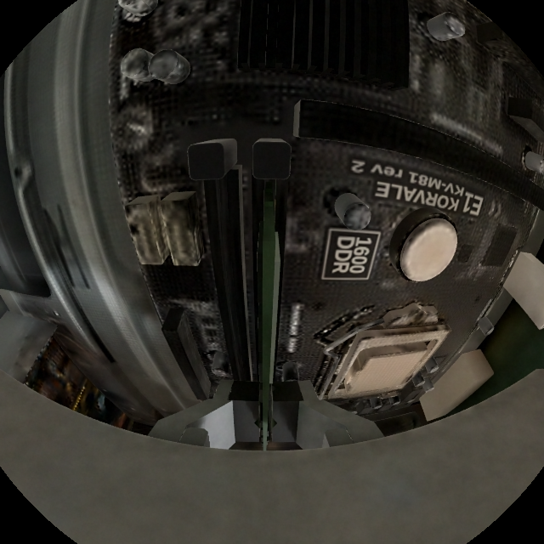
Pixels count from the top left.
Given the gripper's current pointing direction, how far ahead of the fingertips is the point at (454, 381)? Reply in plain English.
=> The remaining forward travel before the fingers are even with the point at (454, 381) is 1.6 cm.
sideways + vertical offset from gripper axis to the point at (76, 332)
Reply in plain English.
=> Getting the TCP in line with the point at (76, 332) takes 11.3 cm to the left and 1.2 cm up.
In the camera's picture, would you move the gripper up or down to point at the point at (454, 381)? Reply in plain English.
=> From the wrist cam's viewpoint, getting the tool on the point at (454, 381) means going down.
Robot: what's my move to the point at (418, 399) in my own frame, on all axes? Reply in plain English.
=> My fingers reach the point at (418, 399) once I move 11.9 cm to the right, 5.2 cm down and 5.1 cm forward.
Left/right offset of the point at (454, 381) with respect to the end effector? Reply in plain English.
=> To line the gripper up with the point at (454, 381), it needs to move 11.7 cm to the right.
Compute the distance along the gripper's forward axis from the finger tips to the point at (76, 332). Reply in plain English.
=> The axial distance from the jaws to the point at (76, 332) is 2.1 cm.
